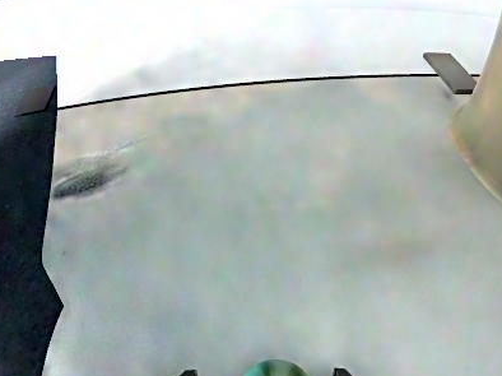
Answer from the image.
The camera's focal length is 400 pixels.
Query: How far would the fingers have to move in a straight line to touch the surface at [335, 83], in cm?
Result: ~15.7 centimetres
